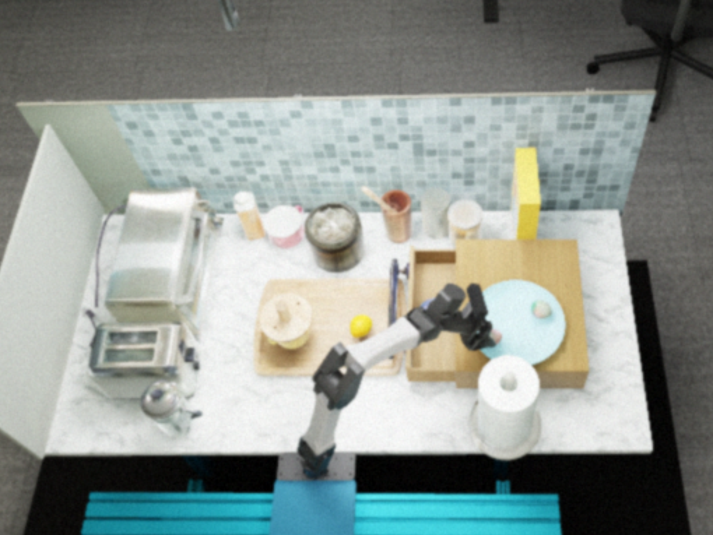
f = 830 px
The distance from the camera to the silver toaster oven at 157,284 comes out to 2.28 m.
The depth of the paper towel roll at 505,408 is 1.92 m.
From where the picture was taken, the dark round pot at 334,256 is about 2.39 m away.
The scene depth at the paper towel holder at 530,444 is 2.13 m.
The distance separating the yellow cereal box at 526,208 and the paper towel roll at 505,408 is roughly 0.57 m.
Taking depth into account, the point at 434,85 and the silver toaster oven at 157,284 are 1.91 m apart.
